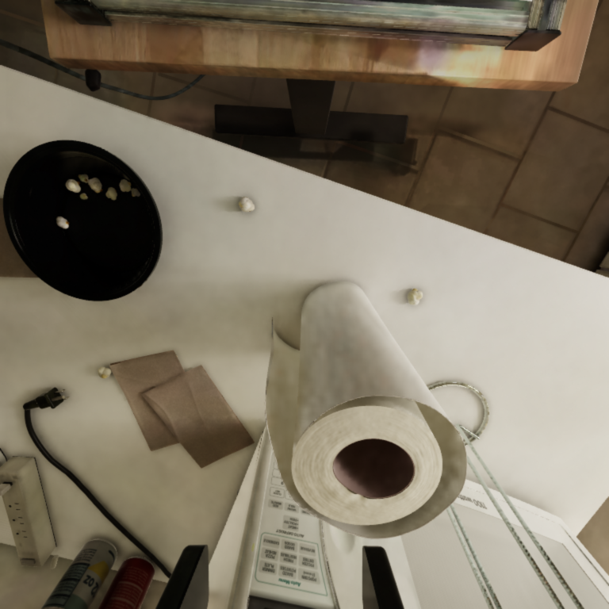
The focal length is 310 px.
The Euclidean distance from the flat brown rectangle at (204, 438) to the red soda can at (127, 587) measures 314 mm.
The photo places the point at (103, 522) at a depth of 570 mm.
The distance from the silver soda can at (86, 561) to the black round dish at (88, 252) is 538 mm.
